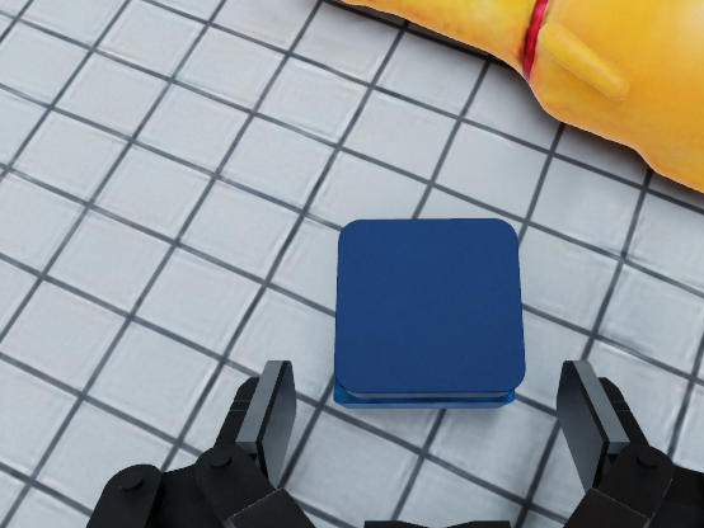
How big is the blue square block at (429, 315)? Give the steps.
Real span ≈ 6.8 cm
Edge pixels: (429, 218), (429, 408)
Span in pixels = 408 - 218 = 190 px
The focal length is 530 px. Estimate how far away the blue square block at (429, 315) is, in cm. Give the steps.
Depth = focal length × real span / span in pixels = 530 × 6.8 / 190 = 19.0 cm
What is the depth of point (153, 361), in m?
0.229
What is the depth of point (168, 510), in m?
0.118
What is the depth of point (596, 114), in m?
0.221
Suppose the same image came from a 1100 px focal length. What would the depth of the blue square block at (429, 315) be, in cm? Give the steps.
Depth = focal length × real span / span in pixels = 1100 × 6.8 / 190 = 39.4 cm
